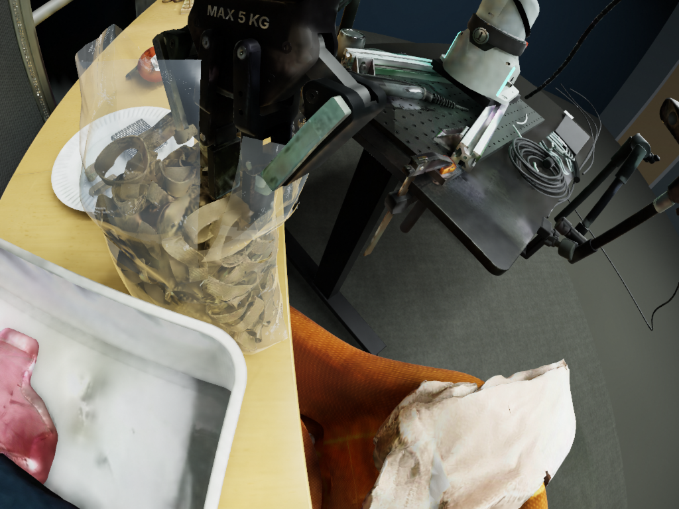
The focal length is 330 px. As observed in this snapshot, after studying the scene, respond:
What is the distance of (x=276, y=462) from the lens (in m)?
0.252

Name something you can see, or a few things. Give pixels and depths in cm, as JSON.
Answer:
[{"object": "light pink cloth", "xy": [441, 447], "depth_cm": 28.8}]

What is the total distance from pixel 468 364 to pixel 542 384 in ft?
3.170

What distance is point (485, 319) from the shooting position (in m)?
1.288

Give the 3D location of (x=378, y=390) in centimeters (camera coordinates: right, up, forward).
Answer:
(5.4, -18.7, 42.3)

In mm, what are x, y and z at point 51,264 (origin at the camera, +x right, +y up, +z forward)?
(-172, -6, 142)

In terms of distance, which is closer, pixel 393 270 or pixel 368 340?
pixel 368 340

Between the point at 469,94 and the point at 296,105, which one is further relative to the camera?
the point at 469,94

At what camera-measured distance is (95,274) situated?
0.297m

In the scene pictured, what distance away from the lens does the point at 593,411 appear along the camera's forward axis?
1.148m

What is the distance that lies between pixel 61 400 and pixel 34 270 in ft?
0.535

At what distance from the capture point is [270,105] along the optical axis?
146 mm

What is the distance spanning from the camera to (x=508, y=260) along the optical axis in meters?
0.423

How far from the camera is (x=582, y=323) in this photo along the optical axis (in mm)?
1425

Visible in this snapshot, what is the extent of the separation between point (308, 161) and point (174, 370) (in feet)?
0.814

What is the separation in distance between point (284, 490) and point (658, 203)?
471mm

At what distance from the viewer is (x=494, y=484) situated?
24.7 cm

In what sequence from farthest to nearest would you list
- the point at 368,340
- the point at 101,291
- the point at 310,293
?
the point at 310,293, the point at 368,340, the point at 101,291
